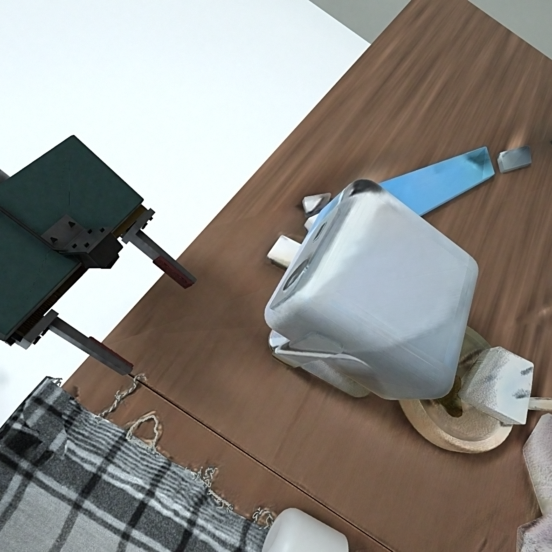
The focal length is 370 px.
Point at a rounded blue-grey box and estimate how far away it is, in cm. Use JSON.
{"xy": [342, 294], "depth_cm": 31.8}
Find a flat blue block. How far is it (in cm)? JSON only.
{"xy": [429, 183], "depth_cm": 64.9}
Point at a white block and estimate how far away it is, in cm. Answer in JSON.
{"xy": [501, 374], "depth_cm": 48.6}
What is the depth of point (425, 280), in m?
0.362
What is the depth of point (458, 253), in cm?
39.2
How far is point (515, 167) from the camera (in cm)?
74.5
